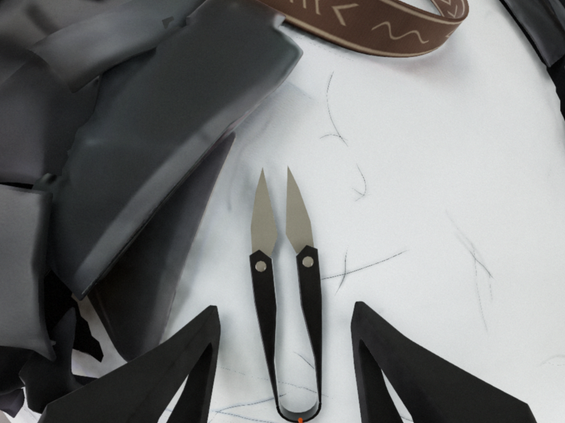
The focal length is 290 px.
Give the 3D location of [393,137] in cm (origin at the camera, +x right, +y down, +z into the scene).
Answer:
(5.1, -3.4, 12.4)

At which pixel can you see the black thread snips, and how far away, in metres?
(266,242), 0.113 metres

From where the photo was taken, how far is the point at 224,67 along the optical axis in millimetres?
106

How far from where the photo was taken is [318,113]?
126 millimetres

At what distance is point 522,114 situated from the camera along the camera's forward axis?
4.94 inches

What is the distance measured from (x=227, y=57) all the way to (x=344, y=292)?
10.8 centimetres

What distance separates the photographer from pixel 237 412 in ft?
0.351

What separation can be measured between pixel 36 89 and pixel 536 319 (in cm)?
25.6

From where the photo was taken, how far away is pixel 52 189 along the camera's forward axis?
3.19 inches

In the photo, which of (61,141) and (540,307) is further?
(540,307)

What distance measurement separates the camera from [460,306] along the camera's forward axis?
112 millimetres

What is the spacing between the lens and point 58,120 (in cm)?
8.2

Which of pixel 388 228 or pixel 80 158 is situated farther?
pixel 388 228

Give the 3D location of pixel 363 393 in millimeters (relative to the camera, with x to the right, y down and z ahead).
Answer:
(28, 62, 84)

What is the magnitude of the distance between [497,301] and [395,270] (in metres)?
0.060

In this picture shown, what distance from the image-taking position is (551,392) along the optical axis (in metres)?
0.100

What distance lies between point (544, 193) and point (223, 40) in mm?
184

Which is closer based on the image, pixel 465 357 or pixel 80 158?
pixel 80 158
